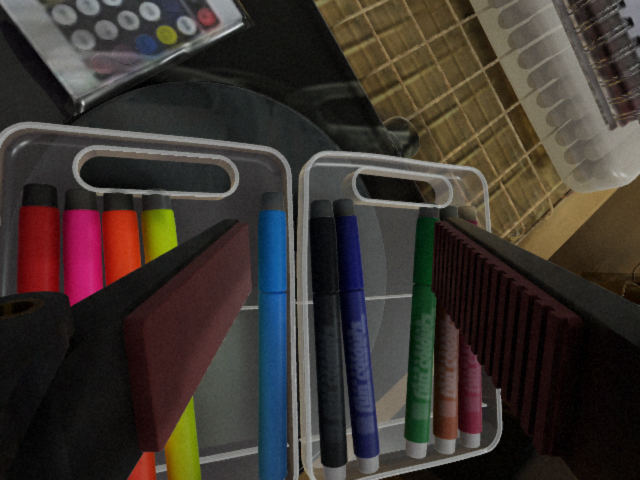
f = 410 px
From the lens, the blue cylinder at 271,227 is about 0.167 metres away.
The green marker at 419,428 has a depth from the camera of 0.189 metres.
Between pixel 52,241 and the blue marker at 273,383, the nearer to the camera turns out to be pixel 52,241.
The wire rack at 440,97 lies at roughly 0.276 metres from the camera.
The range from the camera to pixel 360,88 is 0.216 metres.
